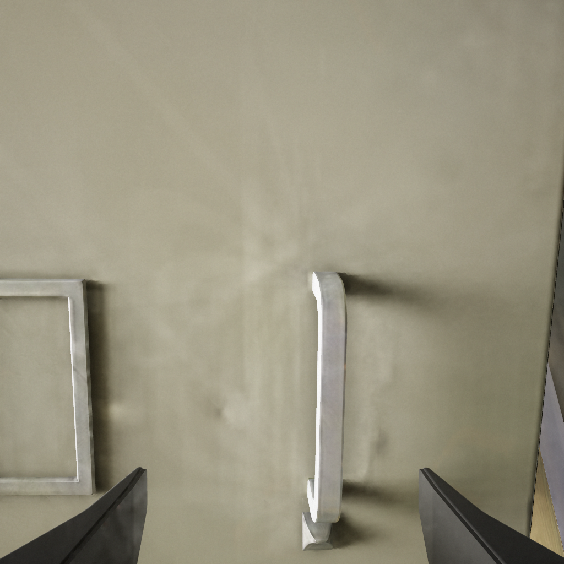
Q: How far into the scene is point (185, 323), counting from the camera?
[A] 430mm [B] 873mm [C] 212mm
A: [C]
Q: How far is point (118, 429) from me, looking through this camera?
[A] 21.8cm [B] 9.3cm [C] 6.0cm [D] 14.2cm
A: [A]
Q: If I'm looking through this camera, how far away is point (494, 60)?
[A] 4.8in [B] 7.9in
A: [B]
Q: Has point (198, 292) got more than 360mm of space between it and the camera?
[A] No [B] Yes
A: [A]
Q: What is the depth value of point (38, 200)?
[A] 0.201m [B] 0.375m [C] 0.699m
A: [A]
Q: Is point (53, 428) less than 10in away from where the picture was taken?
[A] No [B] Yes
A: [B]
